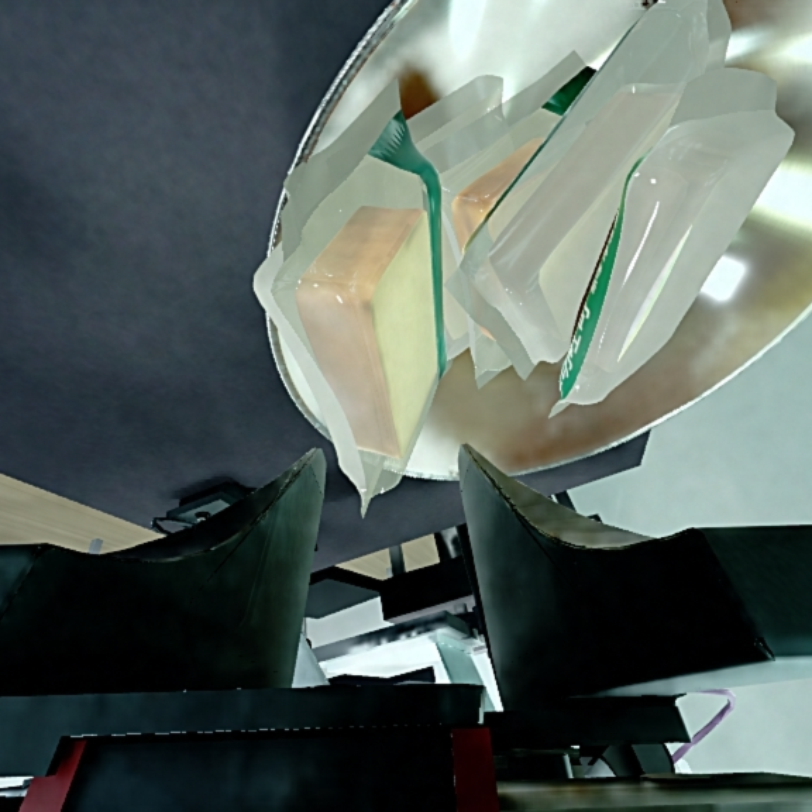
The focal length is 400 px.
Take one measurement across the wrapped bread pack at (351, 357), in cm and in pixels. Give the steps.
Physical size ≈ 15.0 cm
Edges: (343, 131), (356, 486)
Size in the image = √((356 − 343)² + (486 − 131)²) = 355 px
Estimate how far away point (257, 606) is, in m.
0.09
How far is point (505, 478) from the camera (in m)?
0.11
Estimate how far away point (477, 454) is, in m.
0.13
